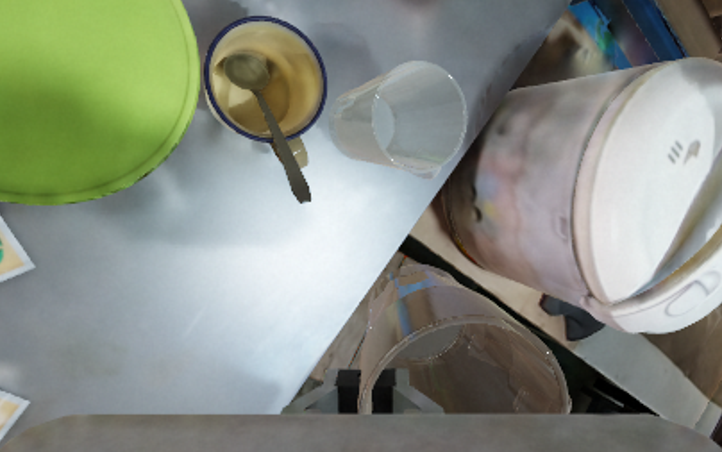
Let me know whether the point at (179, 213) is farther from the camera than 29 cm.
Yes
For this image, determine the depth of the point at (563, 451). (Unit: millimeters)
120 mm
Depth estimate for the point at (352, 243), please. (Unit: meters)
0.45 m
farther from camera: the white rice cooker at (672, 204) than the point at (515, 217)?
No
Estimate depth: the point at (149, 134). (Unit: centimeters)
24 cm
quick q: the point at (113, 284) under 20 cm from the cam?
No
